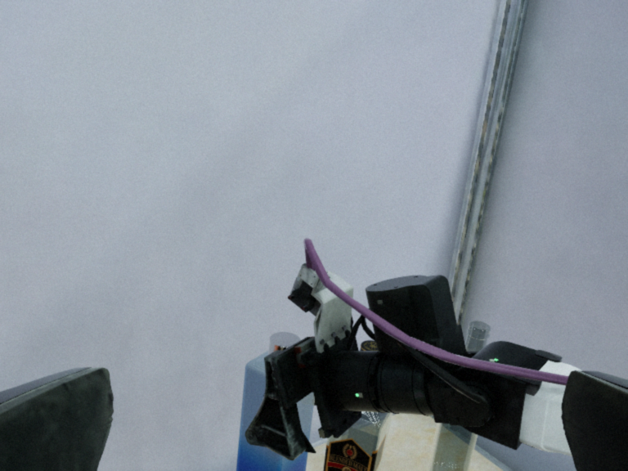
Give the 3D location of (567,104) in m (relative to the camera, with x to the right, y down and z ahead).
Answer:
(0.363, -0.188, 0.896)

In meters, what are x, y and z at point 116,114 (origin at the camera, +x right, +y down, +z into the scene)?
(-0.202, -0.124, 0.640)

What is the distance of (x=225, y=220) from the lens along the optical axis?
0.764m

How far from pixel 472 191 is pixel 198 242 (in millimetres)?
488

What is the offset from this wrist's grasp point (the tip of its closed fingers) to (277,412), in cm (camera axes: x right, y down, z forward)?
(-3.9, 15.1, 49.7)

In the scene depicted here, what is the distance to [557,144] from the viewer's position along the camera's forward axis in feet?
3.007

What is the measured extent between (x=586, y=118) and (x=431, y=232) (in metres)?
0.285

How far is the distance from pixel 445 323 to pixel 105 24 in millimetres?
426

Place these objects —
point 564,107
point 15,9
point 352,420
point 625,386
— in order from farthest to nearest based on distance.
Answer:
point 564,107 → point 352,420 → point 15,9 → point 625,386

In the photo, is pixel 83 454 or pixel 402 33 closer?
pixel 83 454

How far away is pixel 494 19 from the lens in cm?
94.0

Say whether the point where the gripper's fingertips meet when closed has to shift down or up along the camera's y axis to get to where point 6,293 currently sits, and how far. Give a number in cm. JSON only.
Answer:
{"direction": "down", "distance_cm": 3.7}

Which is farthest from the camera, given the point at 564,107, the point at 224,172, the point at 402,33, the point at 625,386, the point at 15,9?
the point at 564,107

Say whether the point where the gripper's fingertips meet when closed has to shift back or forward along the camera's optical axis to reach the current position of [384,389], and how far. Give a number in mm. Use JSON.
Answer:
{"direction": "forward", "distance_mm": 446}

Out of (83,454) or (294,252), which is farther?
(294,252)

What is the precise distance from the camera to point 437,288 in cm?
53.5

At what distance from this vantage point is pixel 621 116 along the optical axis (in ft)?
2.746

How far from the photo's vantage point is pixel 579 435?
113 mm

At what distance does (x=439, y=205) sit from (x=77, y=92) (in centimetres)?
59.4

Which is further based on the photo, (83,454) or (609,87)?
(609,87)

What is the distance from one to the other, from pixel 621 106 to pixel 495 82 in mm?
186

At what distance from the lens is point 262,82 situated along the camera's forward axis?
0.732m

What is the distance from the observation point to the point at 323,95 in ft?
2.598

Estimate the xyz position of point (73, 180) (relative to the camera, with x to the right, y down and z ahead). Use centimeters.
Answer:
(-24.5, -5.6, 63.5)

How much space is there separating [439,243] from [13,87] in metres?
0.687

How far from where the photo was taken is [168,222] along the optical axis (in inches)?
28.25

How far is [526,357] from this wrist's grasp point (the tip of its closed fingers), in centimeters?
44.4
